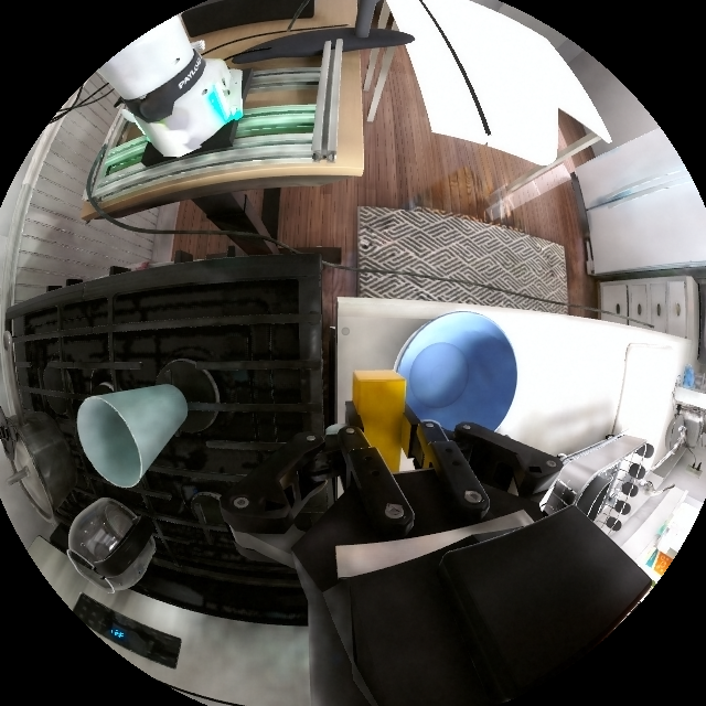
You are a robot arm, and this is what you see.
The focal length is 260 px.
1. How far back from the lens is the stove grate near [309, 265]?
About 0.278 m.
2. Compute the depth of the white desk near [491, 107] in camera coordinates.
About 0.394 m.
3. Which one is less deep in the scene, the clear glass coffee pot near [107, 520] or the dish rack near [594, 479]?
The clear glass coffee pot.
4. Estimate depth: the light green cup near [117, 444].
About 0.189 m.
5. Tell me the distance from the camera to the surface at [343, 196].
About 1.156 m.
